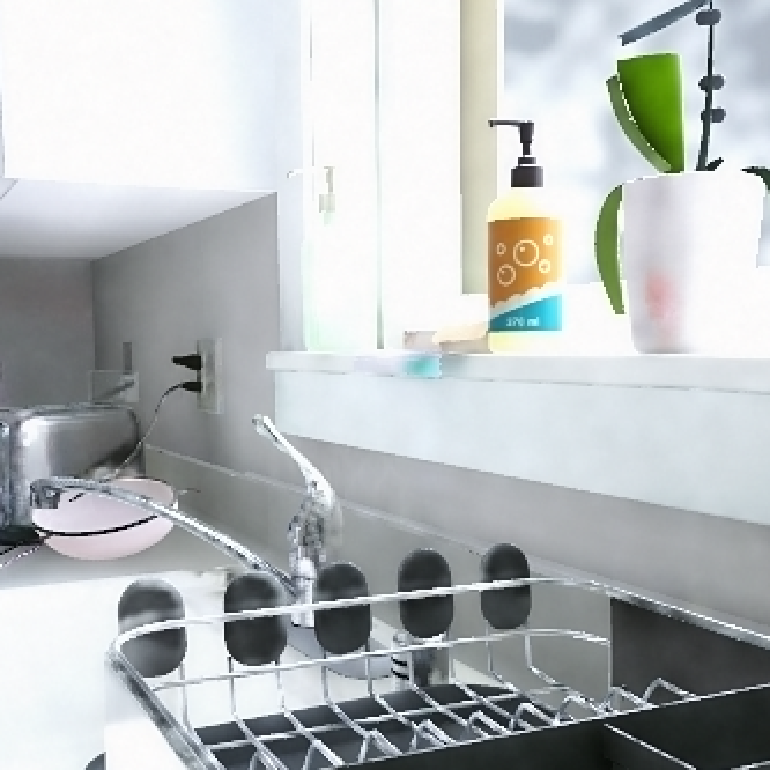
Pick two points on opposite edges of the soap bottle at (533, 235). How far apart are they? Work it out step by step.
Actual size ≈ 6.0 cm
Endpoints: (488, 235), (566, 235)
Size in pixels = 566 - 488 = 78 px
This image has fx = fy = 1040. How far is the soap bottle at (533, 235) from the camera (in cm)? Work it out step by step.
Depth = focal length · actual size / size in pixels = 1040 · 6.0 / 78 = 80.0 cm
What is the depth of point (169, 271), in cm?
178.6
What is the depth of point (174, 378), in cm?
180.5
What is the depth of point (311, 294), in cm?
110.6
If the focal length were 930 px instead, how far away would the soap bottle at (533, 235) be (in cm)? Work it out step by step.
Depth = focal length · actual size / size in pixels = 930 · 6.0 / 78 = 71.5 cm
